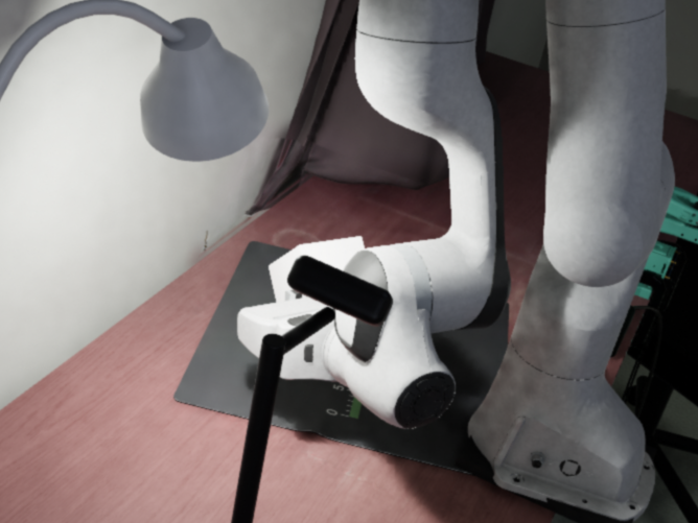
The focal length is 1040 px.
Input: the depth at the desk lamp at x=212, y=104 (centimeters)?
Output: 83 cm.
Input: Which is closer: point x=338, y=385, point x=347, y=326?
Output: Point x=347, y=326.
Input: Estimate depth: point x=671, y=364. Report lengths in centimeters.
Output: 201 cm.
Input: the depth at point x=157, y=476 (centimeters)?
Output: 111 cm.
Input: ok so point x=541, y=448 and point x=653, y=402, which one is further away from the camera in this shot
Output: Point x=653, y=402.
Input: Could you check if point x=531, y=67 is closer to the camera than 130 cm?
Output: No.
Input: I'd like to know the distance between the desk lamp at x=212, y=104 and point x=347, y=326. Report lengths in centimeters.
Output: 30 cm.
